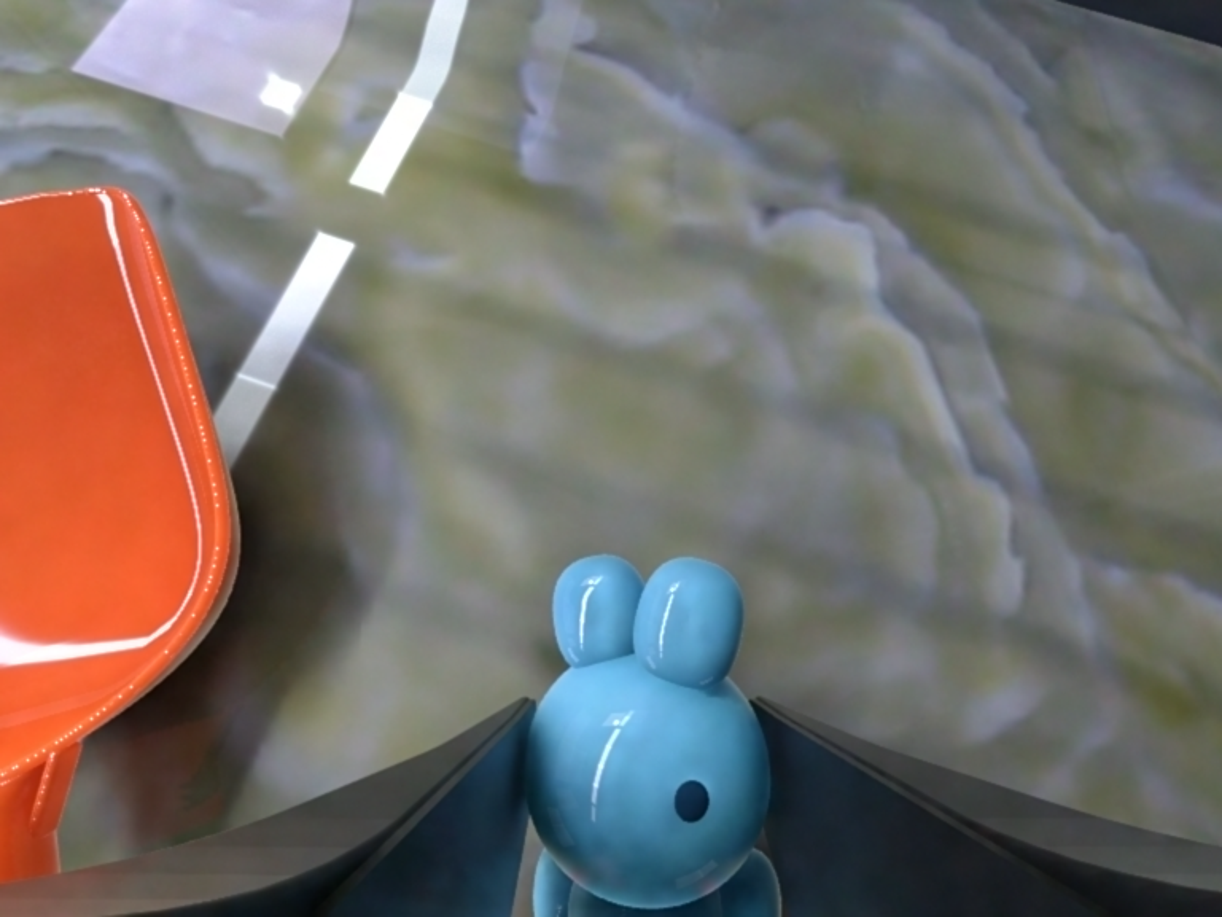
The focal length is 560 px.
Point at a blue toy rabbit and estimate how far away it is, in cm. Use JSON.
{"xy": [618, 750], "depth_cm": 7.8}
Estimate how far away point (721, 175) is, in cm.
17.2
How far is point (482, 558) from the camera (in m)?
0.138
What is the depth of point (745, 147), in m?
0.175
